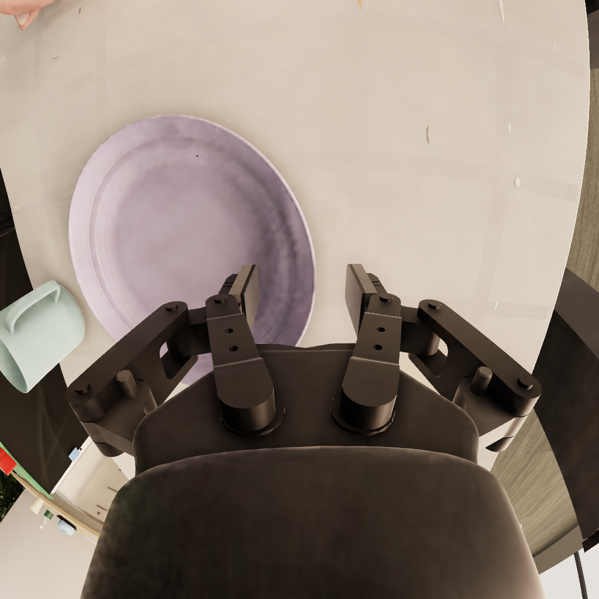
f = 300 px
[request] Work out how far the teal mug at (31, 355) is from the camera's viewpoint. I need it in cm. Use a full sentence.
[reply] The camera sees the teal mug at (31, 355) at a depth of 19 centimeters.
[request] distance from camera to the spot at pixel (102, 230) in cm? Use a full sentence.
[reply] The spot at pixel (102, 230) lies at roughly 20 centimeters from the camera.
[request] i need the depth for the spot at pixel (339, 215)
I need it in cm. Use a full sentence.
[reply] The distance from the camera to the spot at pixel (339, 215) comes out to 17 centimeters.
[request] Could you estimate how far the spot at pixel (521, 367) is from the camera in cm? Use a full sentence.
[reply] Seen from the camera, the spot at pixel (521, 367) lies at a depth of 7 centimeters.
